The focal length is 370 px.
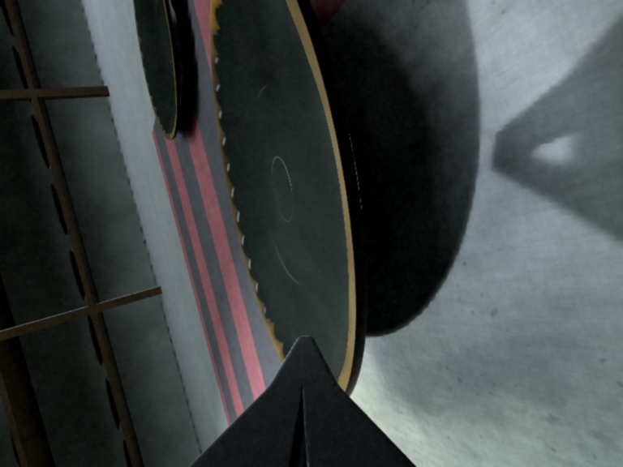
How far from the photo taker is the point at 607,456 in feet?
0.489

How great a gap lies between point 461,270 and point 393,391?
128mm

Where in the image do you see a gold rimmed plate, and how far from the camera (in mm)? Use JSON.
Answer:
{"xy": [269, 97], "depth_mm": 250}

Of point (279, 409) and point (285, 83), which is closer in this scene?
point (279, 409)

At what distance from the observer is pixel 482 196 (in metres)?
0.171

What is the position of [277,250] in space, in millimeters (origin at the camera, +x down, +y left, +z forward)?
(15, 31, 325)

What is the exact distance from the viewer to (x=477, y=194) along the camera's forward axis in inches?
6.83

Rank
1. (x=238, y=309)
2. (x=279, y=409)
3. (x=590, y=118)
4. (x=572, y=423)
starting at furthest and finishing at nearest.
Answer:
(x=238, y=309) > (x=572, y=423) > (x=590, y=118) > (x=279, y=409)

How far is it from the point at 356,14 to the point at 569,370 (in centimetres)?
21.5

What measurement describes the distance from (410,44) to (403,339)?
0.180 meters

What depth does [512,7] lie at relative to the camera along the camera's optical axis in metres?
0.142

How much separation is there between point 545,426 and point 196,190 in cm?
65.3

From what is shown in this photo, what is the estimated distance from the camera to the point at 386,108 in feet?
0.698

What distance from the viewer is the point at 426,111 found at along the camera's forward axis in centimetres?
18.8

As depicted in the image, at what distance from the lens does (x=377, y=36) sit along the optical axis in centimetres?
20.7

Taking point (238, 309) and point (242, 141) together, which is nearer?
point (242, 141)

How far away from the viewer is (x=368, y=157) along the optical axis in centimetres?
23.6

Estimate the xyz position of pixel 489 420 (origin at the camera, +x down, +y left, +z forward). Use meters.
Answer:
(0.101, -0.097, 0.198)
